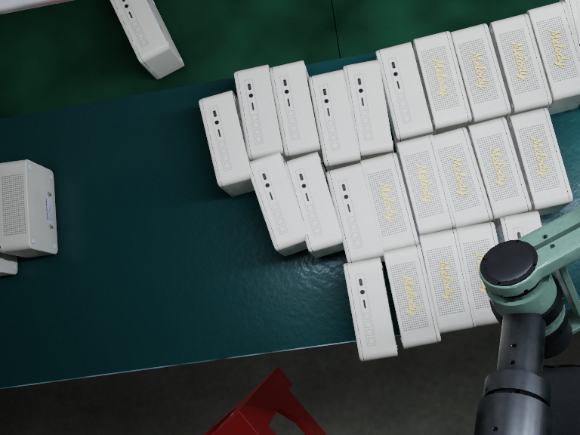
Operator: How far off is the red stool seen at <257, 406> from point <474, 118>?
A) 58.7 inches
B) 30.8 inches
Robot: B) 30.8 inches
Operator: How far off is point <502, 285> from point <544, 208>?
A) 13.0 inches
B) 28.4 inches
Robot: A) 13.0 inches
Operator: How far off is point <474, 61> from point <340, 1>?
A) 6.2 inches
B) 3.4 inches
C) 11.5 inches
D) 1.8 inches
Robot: C) 11.5 inches
